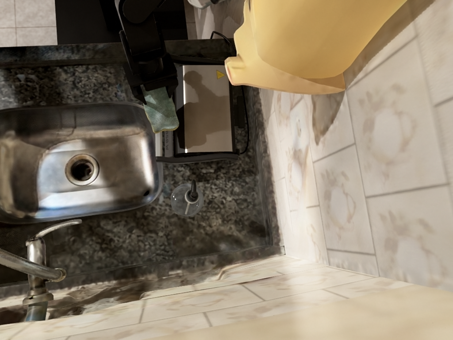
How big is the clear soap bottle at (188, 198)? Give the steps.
True size ≈ 7.4 cm
Endpoints: (172, 207), (202, 192)
Size in pixels = √((202 - 172)² + (207 - 192)²) = 34 px
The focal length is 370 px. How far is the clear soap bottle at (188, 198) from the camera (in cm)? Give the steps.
Distance from the camera = focal length × true size / size in pixels = 370 × 7.4 / 34 = 80.5 cm
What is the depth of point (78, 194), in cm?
108.1
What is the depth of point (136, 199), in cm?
109.6
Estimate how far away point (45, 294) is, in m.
0.655
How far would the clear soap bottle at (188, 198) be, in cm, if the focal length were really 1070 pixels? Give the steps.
Distance from the camera = focal length × true size / size in pixels = 1070 × 7.4 / 34 = 232.9 cm
